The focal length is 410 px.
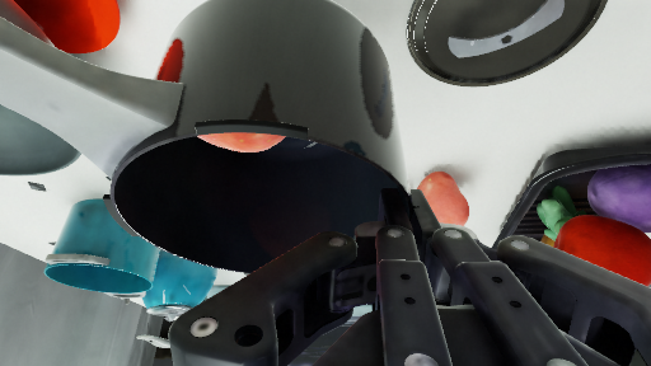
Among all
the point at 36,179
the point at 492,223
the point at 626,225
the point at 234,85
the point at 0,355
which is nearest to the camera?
the point at 234,85

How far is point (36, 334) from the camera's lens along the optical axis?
3.898ft

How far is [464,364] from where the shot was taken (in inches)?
3.23

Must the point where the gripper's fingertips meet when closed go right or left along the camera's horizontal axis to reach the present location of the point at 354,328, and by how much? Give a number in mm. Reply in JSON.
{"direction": "left", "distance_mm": 24}

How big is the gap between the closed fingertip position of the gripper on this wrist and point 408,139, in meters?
0.198

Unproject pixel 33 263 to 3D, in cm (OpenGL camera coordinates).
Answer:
(-84.0, -23.2, -118.3)

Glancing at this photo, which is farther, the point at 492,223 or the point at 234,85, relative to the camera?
the point at 492,223

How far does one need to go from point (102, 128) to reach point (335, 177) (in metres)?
0.128

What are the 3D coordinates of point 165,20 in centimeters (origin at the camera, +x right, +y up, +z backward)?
(-10.0, 10.1, -25.7)

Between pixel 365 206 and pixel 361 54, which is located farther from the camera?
pixel 365 206

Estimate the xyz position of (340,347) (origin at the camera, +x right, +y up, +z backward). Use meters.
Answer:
(0.003, -0.035, -0.087)

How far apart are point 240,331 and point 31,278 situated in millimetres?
1384

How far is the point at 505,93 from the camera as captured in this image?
1.011 feet

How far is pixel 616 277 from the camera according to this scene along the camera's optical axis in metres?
0.107

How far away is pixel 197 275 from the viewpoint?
0.614 meters

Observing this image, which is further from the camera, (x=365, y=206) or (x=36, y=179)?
(x=36, y=179)

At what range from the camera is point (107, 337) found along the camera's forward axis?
1464 millimetres

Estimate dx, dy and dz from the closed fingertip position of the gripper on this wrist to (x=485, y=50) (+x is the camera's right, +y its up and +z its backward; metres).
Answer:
(0.065, 0.092, -0.074)

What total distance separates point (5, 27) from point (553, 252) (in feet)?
0.515

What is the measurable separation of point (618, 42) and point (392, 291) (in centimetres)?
27.0

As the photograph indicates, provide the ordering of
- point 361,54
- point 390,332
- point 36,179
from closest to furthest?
point 390,332, point 361,54, point 36,179

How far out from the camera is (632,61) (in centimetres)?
27.9

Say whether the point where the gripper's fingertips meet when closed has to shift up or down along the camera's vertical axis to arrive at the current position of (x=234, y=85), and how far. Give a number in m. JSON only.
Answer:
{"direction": "up", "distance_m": 0.041}

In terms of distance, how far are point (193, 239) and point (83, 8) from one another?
0.158 meters

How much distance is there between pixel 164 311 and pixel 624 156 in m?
0.590

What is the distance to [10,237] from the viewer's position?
581 mm

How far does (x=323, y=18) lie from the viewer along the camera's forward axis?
15.0 centimetres
